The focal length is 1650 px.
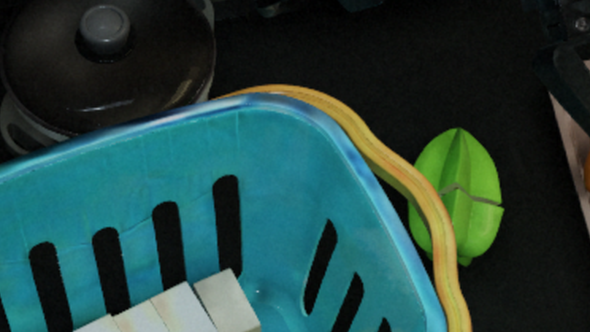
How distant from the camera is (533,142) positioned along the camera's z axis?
3.142ft

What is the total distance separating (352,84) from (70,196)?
0.778ft

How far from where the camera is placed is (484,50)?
0.994 m

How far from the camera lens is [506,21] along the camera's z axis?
3.305ft

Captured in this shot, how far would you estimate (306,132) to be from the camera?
803 millimetres

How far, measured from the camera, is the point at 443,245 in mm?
767

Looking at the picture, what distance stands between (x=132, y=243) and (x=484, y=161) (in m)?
0.205

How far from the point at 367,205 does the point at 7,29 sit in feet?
0.819

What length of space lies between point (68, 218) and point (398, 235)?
16.4 cm

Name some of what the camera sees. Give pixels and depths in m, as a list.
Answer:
- lidded pot (80, 27): 0.880 m

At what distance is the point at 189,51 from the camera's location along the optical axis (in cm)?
89.7

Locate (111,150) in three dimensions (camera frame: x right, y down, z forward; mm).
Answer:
(-87, -8, 788)

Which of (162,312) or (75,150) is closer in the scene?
(75,150)

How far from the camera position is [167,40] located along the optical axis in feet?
2.945

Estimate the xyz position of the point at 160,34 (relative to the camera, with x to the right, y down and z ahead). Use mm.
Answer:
(-73, -71, 899)

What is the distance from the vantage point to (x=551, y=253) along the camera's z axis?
916mm
